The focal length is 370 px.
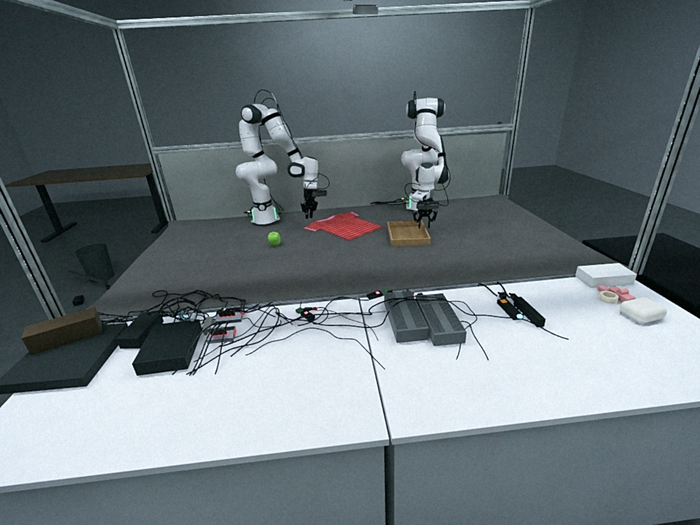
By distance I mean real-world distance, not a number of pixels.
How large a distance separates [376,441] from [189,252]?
62.37 inches

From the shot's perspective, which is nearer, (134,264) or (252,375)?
(252,375)

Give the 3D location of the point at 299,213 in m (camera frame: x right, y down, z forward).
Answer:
(-0.356, -0.347, 2.601)

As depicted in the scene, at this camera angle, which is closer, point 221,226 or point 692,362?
point 692,362

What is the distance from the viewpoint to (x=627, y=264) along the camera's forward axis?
1.81m

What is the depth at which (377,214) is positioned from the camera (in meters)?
2.49

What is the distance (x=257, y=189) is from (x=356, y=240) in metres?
0.72

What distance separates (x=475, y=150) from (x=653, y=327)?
1655 mm

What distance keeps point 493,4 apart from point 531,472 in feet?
8.07

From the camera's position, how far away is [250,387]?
1142 mm

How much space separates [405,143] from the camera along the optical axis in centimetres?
252.0

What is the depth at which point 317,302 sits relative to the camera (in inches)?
61.45

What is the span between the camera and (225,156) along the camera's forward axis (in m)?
2.45

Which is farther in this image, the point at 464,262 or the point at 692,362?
the point at 464,262

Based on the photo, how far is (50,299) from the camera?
140.6cm

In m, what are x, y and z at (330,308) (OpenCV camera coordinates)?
(-0.080, 0.190, 1.513)

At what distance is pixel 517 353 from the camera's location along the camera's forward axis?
1.21 m
